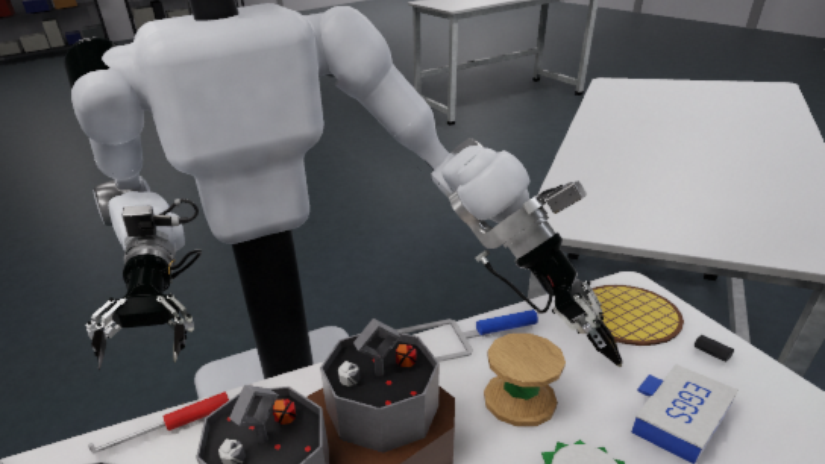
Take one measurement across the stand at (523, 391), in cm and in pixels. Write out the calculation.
Real span ≈ 12.6 cm
Edges: (521, 425), (528, 333)
Span in the image = √((528 − 521)² + (425 − 333)²) = 92 px
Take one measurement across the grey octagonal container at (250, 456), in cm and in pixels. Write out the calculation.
Real span ≈ 13.9 cm
Edges: (196, 456), (329, 456)
Span in the image = 329 − 196 = 133 px
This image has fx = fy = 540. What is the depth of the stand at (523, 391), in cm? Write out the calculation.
Distance = focal length × real span / span in the image = 540 × 12.6 / 92 = 74.0 cm
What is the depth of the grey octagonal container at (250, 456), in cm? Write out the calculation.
Distance = focal length × real span / span in the image = 540 × 13.9 / 133 = 56.4 cm
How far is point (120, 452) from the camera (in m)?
0.767
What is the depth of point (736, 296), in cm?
163.6
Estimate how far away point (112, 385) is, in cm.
196.2
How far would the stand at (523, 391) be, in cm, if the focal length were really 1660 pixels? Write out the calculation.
Distance = focal length × real span / span in the image = 1660 × 12.6 / 92 = 227.3 cm
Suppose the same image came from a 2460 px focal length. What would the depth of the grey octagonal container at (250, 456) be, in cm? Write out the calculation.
Distance = focal length × real span / span in the image = 2460 × 13.9 / 133 = 257.1 cm
